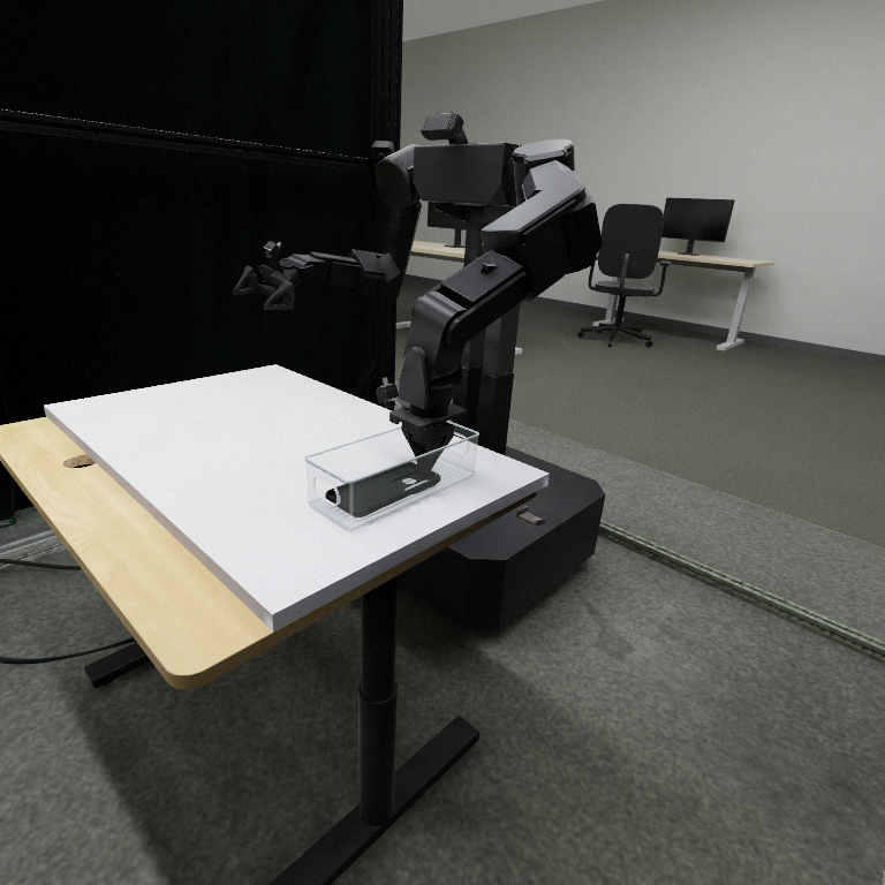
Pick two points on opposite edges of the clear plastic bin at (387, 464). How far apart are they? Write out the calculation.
Real size ≈ 26.0 cm
Edge pixels: (309, 499), (476, 446)
Apparent size = √((476 - 309)² + (499 - 446)²) = 175 px
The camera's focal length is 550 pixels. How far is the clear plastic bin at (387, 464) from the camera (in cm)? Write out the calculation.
Depth = focal length · real size / apparent size = 550 · 26.0 / 175 = 81.7 cm
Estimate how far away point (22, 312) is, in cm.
160.1
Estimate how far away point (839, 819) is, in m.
1.026
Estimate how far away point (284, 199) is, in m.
2.014
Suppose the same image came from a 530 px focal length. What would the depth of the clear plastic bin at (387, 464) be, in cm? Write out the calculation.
Depth = focal length · real size / apparent size = 530 · 26.0 / 175 = 78.7 cm
